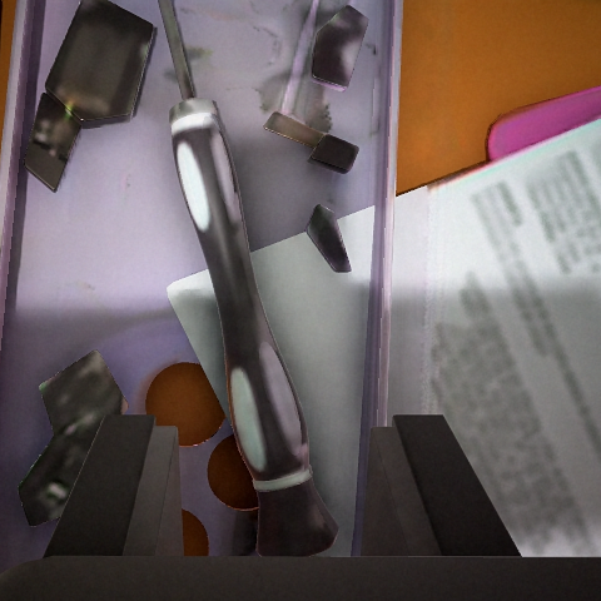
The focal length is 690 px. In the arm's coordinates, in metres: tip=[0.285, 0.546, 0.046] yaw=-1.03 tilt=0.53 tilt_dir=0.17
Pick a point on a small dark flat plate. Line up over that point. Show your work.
Small dark flat plate: pixel (341, 46)
Where the gripper would land: (209, 453)
Gap right in the image ≈ 0.032 m
Gap up in the image ≈ 0.095 m
Image right, in the arm's axes = (cos(yaw), sin(yaw)) = (cos(-1.03), sin(-1.03)) = (0.515, -0.857)
Image up, in the arm's axes = (-sin(yaw), cos(yaw)) = (0.857, 0.515)
Move = gap right × image right + gap up × image up = 0.032 × (0.515, -0.857) + 0.095 × (0.857, 0.515) = (0.098, 0.022) m
New position = tip + move = (0.285, 0.546) + (0.098, 0.022) = (0.383, 0.568) m
Distance to move = √(0.098² + 0.022²) = 0.100 m
Lined up before moving (within 0.02 m)? 0.100 ≥ 0.02, so no
